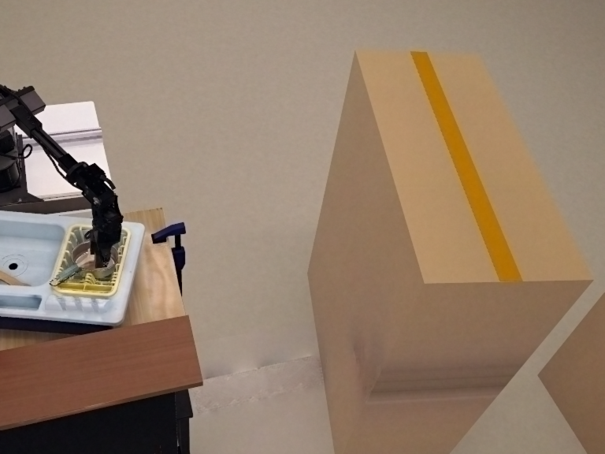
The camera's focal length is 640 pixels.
Comparing how far the surface at <183, 262> and the yellow basket at pixel <105, 289> are from the camera, the nearer is the yellow basket at pixel <105, 289>.
Checking the blue toy sink at pixel <38, 236> against the surface at <31, 124>, the farther from the camera turns out to be the blue toy sink at pixel <38, 236>.
The camera sees the surface at <22, 271> at a depth of 140 centimeters.
Out of the surface at <180, 227> and the surface at <117, 324>, the one further from the camera is the surface at <180, 227>.
From the lens, the surface at <52, 280> is about 131 centimeters away.
The distance of the yellow basket at pixel <105, 289> from the blue toy sink at pixel <38, 236> is about 24 centimeters.
